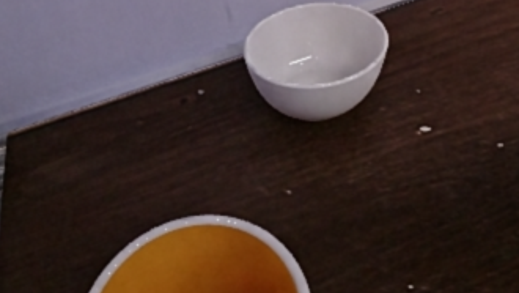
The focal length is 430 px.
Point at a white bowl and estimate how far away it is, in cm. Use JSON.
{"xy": [307, 59], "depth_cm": 40.7}
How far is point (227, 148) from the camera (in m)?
0.372
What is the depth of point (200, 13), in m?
0.454
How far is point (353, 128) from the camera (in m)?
0.365
